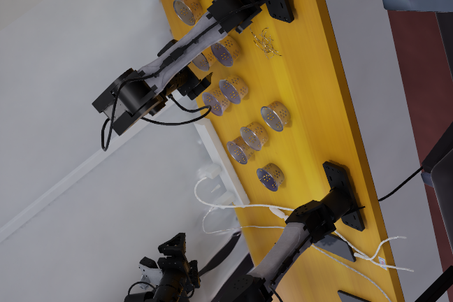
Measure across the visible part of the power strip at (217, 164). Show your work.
Physical size ≈ 7.2 cm
Edge pixels: (204, 170), (229, 159)
Apparent size = √((229 - 204)² + (170 - 159)²) = 27 px
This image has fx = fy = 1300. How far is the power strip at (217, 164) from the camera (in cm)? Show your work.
Distance from the camera = focal length × physical size / apparent size = 1300 × 7.2 / 27 = 346.7 cm
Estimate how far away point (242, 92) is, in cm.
314.1
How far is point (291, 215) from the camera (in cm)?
306.7
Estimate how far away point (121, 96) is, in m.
2.689
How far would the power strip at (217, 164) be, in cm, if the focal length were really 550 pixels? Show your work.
Distance from the camera = focal length × physical size / apparent size = 550 × 7.2 / 27 = 146.7 cm
